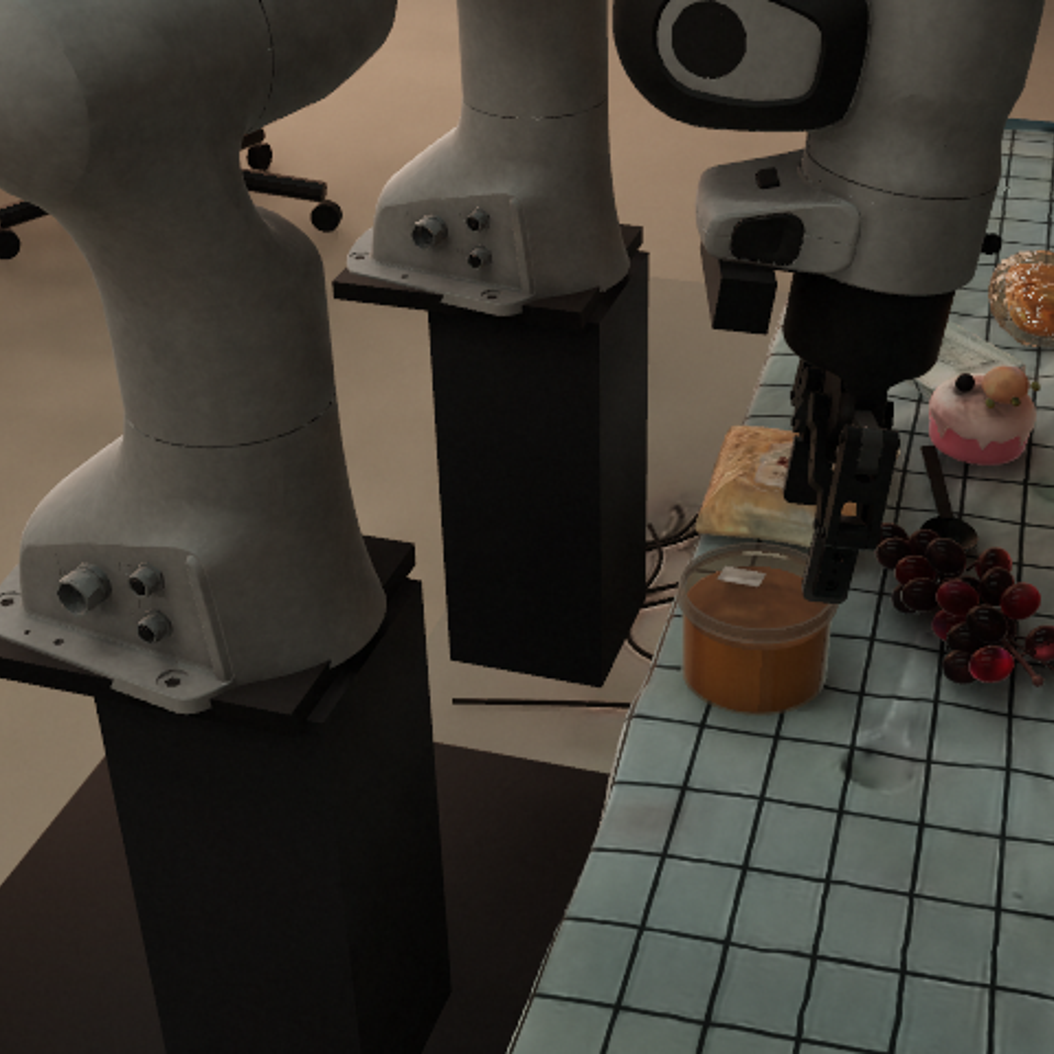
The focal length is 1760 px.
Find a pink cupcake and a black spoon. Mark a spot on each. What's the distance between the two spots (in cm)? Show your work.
Pink cupcake: at (998, 411), depth ≈ 111.5 cm
Black spoon: at (958, 528), depth ≈ 106.3 cm
Offset in the image plane ≈ 8.2 cm
Depth offset = 111.5 − 106.3 = 5.2 cm
Total distance = √(offset in the image plane² + depth offset²) = √(8.2² + 5.2²) = 9.7 cm
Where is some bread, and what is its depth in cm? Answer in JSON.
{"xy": [1030, 282], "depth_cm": 126.5}
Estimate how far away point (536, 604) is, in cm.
148.9
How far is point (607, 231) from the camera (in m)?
1.348
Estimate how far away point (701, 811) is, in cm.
86.1
